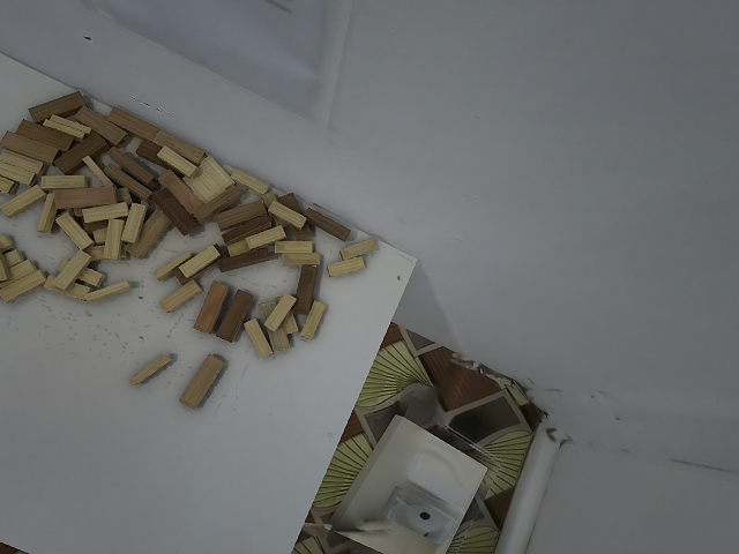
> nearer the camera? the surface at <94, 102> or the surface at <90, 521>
surface at <90, 521>
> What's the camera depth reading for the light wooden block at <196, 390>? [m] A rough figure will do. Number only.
0.60
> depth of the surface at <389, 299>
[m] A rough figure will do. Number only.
0.68
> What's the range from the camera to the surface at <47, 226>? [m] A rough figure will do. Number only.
0.61
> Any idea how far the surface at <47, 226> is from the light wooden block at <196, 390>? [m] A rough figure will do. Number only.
0.28
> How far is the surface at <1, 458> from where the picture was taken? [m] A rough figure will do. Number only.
0.56
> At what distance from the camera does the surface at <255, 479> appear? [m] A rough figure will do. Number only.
0.61
